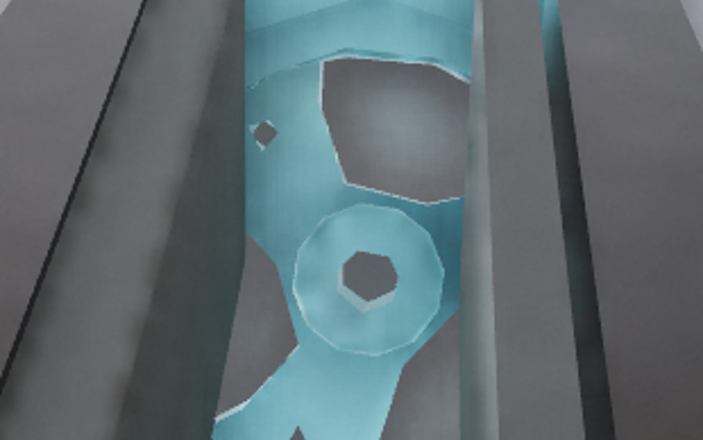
Is the gap between the camera and the spot at pixel (284, 436) smaller than 5 centimetres? (yes/no) no
I'd like the distance from the camera to the spot at pixel (257, 21). Measure in centimetres. 8.0 centimetres
How distant is the spot at pixel (663, 87) from the spot at pixel (524, 23) (centimetres)? 0.6 centimetres
Tell me how far into the scene the spot at pixel (100, 35) sits, measured from the camera. Measure in centimetres. 6.3 centimetres
